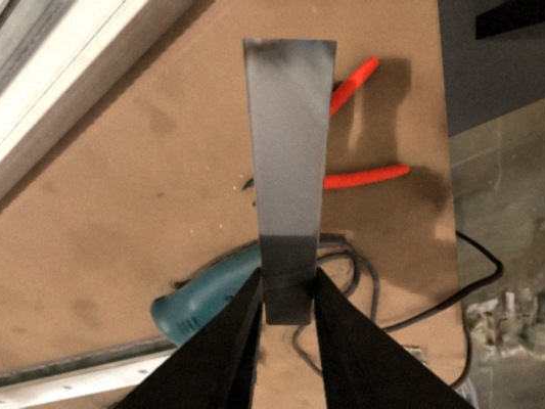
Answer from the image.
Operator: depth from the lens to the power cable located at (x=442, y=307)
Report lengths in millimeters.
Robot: The power cable located at (x=442, y=307) sits about 255 millimeters away.
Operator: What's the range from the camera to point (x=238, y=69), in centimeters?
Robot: 15.7 centimeters.
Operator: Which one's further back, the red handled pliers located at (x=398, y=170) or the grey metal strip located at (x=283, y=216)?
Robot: The red handled pliers.
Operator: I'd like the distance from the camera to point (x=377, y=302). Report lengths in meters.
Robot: Looks like 0.262 meters.
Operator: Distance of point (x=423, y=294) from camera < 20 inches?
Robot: Yes
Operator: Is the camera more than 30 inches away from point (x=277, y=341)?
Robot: No
